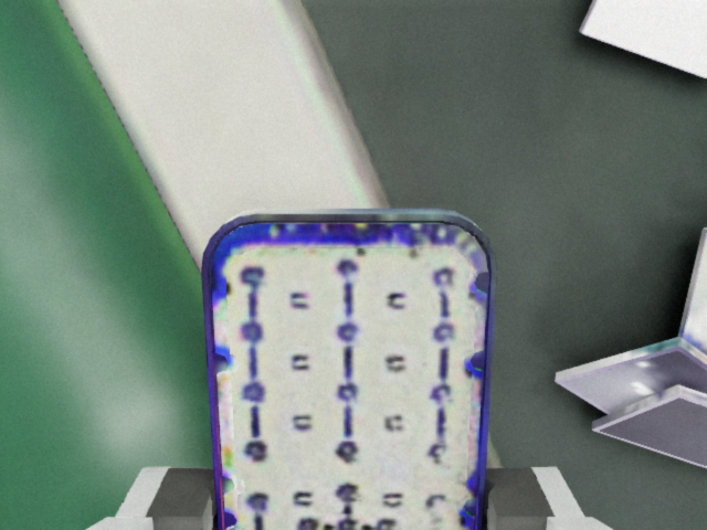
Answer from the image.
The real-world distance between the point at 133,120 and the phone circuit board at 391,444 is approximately 9.6 cm.
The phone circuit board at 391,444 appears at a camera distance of 11.4 cm.
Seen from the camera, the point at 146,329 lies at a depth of 17.0 cm.
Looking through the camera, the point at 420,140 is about 15.6 cm away.
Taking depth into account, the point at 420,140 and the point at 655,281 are 7.0 cm apart.
